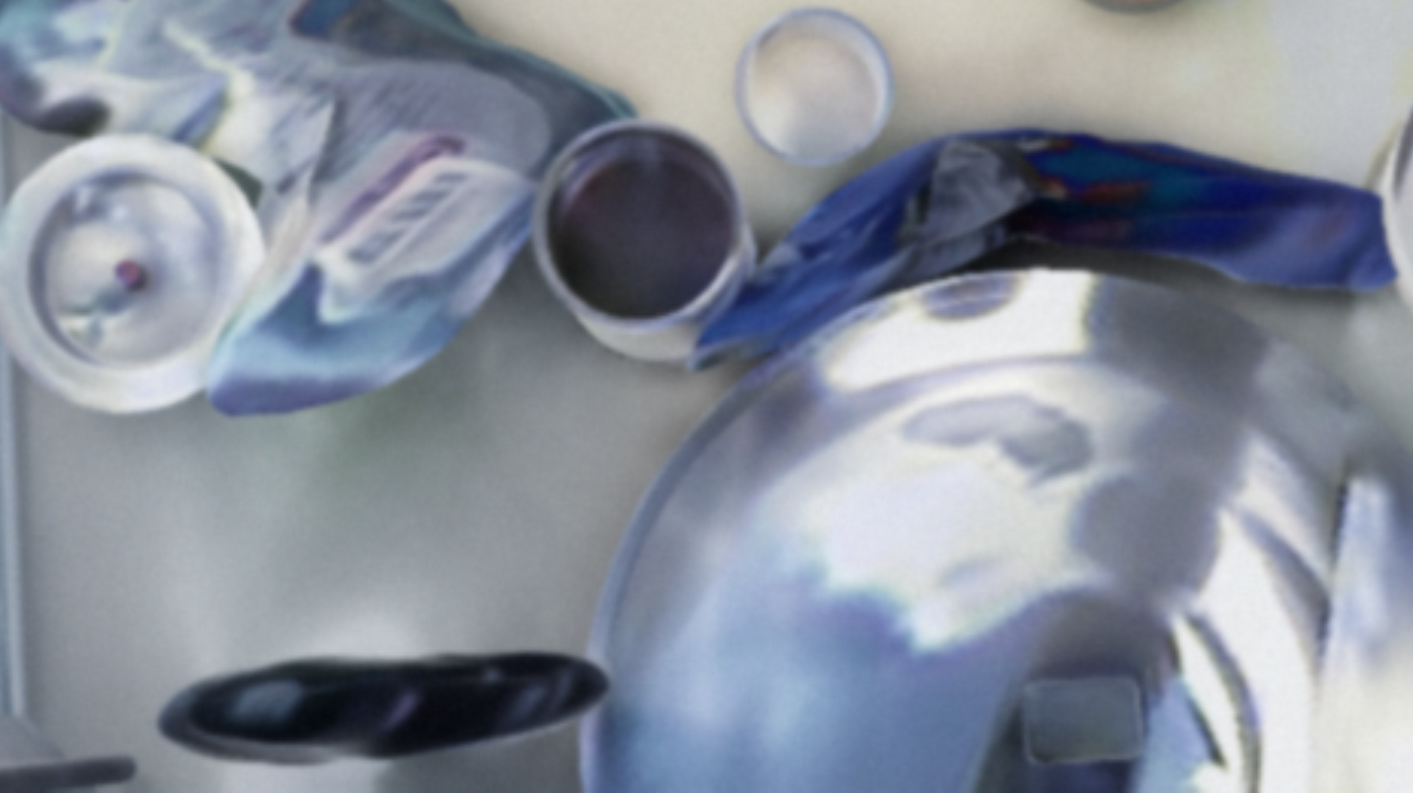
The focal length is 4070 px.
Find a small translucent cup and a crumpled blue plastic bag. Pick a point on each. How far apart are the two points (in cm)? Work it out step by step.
Small translucent cup: pixel (803, 98), depth ≈ 133.9 cm
Crumpled blue plastic bag: pixel (1080, 192), depth ≈ 130.2 cm
Difference in the image plane ≈ 9.2 cm
Depth difference = 133.9 - 130.2 = 3.7 cm
Total distance = √(difference in the image plane² + depth difference²) = √(9.2² + 3.7²) = 9.9 cm
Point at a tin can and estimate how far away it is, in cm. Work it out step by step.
Pixel: (660, 195)
Opposite edges: (570, 309), (721, 158)
Size in the image = √((721 - 570)² + (309 - 158)²) = 214 px
Real size ≈ 6.5 cm
Depth = focal length × real size / size in the image = 4070 × 6.5 / 214 = 123.6 cm
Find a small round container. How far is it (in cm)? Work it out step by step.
Pixel: (141, 274)
Opposite edges: (59, 394), (176, 143)
Size in the image = √((176 - 59)² + (394 - 143)²) = 277 px
Real size ≈ 8.7 cm
Depth = focal length × real size / size in the image = 4070 × 8.7 / 277 = 127.8 cm
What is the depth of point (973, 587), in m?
1.25
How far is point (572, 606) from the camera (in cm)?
132.3
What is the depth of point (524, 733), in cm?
124.3
